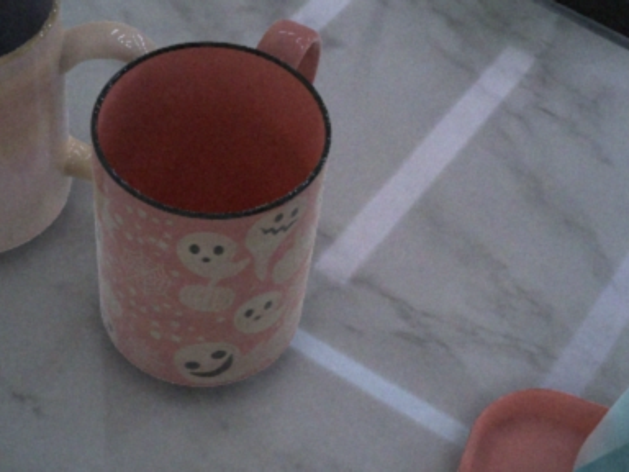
Measured in 3D, the distance from the pink patterned mug at (207, 169) to pixel (439, 315) is 0.124 metres.
Seen from the camera, the pink patterned mug at (207, 169) lies at a depth of 0.536 metres.
Measured from the camera, pixel (22, 341) is 0.531 metres away.
